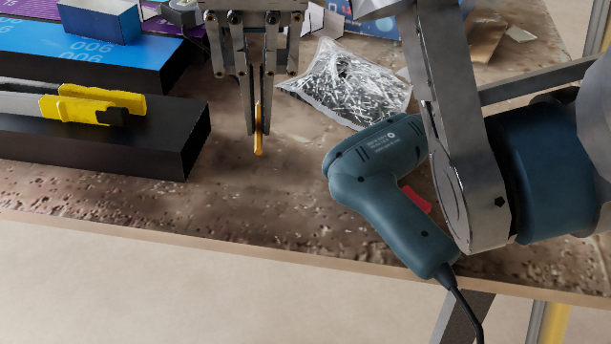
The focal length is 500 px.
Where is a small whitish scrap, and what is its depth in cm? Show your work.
Location: (519, 36)
Edges: (507, 28), (531, 41)
Span in the image = √((531 − 507)² + (41 − 28)²) = 27 px
Real span ≈ 4.7 cm
Distance from the camera = focal length × real span / span in the image = 500 × 4.7 / 27 = 87.0 cm
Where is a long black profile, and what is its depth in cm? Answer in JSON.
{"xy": [133, 148], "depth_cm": 51.2}
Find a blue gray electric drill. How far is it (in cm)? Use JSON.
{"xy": [369, 163], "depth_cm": 49.9}
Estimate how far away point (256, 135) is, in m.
0.483
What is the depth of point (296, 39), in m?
0.401
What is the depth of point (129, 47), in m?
0.665
